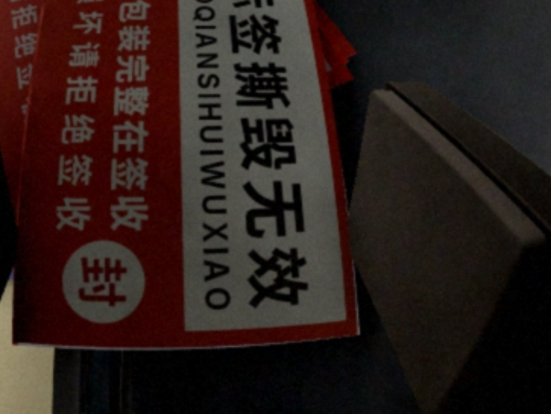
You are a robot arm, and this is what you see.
measured depth of the point at (149,370): 7.5 cm
camera-to-point at (129,112) distance: 7.4 cm
camera range to the point at (113,332): 6.5 cm
farther object (the point at (515,129) | the point at (170,334)): the point at (515,129)
the point at (289,382) camera range: 7.9 cm
the point at (129,112)–the point at (149,370) distance: 4.5 cm
